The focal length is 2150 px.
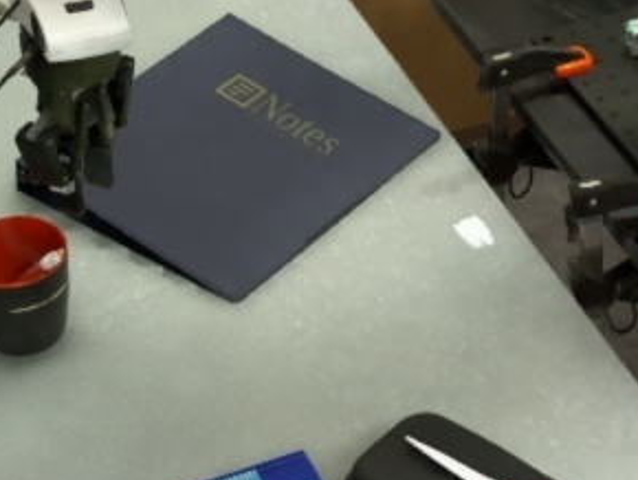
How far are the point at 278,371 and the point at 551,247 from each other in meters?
1.328

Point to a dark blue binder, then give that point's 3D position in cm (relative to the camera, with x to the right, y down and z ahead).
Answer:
[265,137], at (-4.9, -9.3, 195.7)

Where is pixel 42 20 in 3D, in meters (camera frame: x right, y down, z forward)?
(-0.200, -0.159, 1.547)

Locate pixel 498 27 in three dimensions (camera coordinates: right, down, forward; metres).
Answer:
(0.166, -0.197, 2.000)

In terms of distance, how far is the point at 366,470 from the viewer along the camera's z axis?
158.3 cm

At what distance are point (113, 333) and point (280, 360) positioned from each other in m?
0.145

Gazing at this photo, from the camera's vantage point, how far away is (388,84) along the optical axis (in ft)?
6.711

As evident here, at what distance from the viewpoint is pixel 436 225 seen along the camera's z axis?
188.2 centimetres

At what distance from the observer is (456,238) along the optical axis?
6.125 ft

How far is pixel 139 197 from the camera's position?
1.892 meters

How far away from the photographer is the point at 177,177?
191.3cm

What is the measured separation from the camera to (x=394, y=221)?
1888 mm

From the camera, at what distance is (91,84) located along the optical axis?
5.333ft
